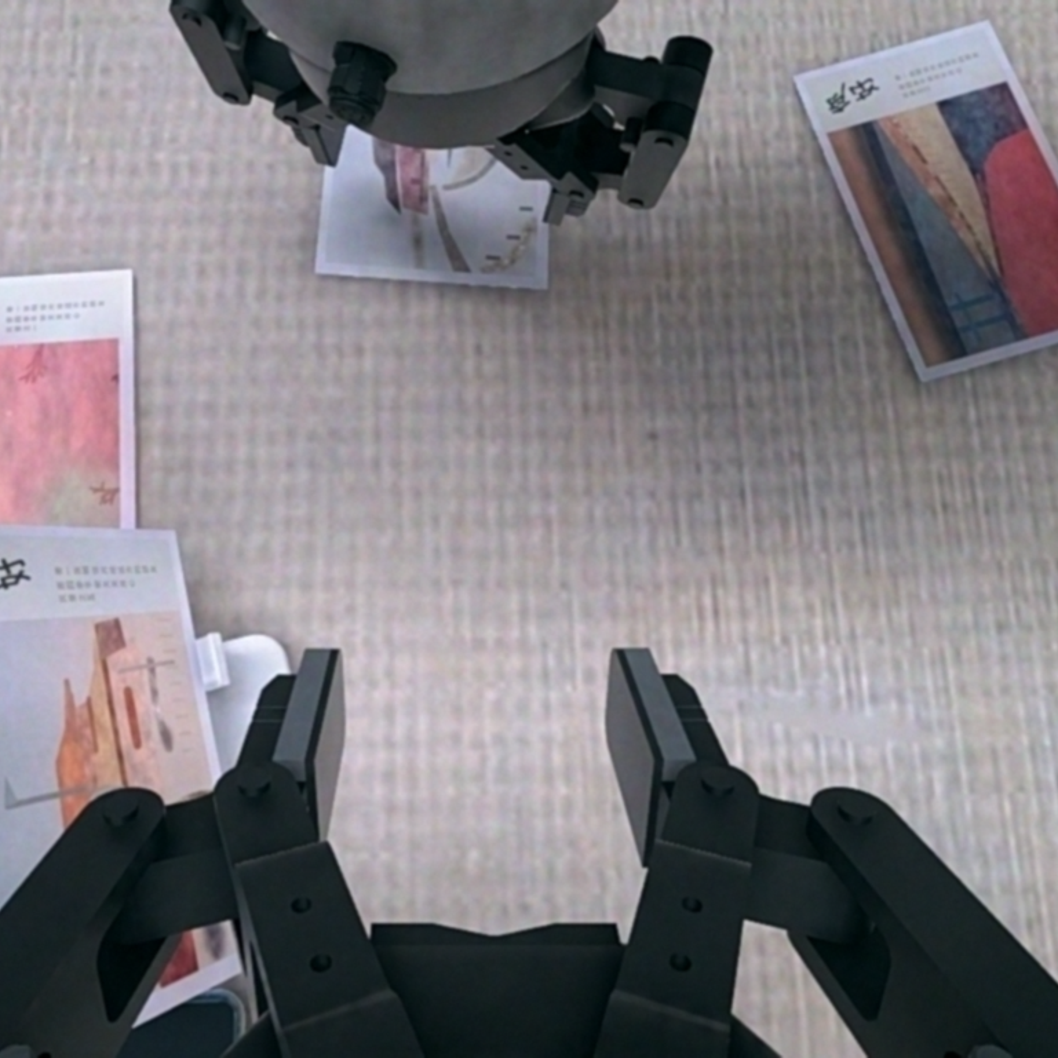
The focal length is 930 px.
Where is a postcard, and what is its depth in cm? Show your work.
Position in the image: (927, 177)
Edges: (899, 45), (1029, 351)
Size in pixels = √((1029 − 899)² + (351 − 45)²) = 332 px
Actual size ≈ 13.9 cm
Depth = focal length × actual size ÷ size in pixels = 930 × 13.9 ÷ 332 = 38.9 cm
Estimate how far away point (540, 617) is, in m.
0.344
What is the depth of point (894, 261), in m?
0.369
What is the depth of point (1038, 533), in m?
0.352
